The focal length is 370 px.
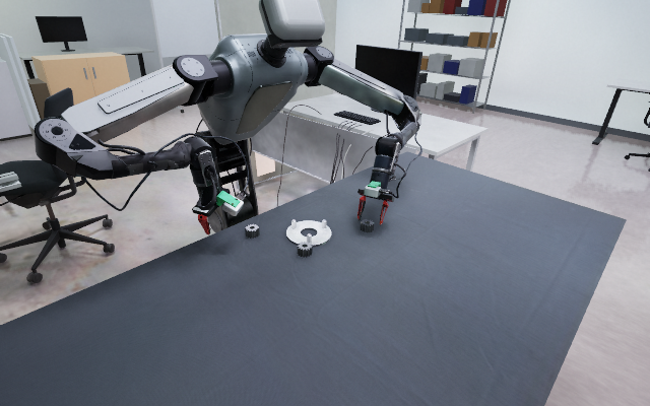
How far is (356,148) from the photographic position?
92.40 inches

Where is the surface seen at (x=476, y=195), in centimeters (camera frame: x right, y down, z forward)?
(57.5, -2.9, 140.4)

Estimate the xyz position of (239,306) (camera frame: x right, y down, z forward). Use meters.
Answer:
(-0.198, 0.237, 0.853)

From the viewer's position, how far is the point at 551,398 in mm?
1651

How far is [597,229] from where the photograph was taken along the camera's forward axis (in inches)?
47.51

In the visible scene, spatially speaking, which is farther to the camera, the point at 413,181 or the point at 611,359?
the point at 611,359

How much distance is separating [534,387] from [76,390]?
834 millimetres

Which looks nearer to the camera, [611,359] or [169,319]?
[169,319]

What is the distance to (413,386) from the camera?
27.03 inches

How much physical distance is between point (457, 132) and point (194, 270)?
2.16 metres

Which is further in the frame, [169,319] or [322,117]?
[322,117]

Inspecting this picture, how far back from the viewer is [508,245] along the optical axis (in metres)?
1.11

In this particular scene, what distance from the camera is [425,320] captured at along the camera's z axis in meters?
0.83

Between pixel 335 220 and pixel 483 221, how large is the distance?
0.49 meters

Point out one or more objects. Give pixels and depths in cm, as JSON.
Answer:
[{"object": "keyboard", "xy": [363, 119], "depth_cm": 273.4}, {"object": "round metal plate", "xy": [301, 226], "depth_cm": 115.0}, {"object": "swivel chair", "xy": [45, 183], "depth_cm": 211.8}]

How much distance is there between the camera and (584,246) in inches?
44.08

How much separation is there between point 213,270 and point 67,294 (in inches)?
66.94

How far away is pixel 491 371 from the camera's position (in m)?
0.72
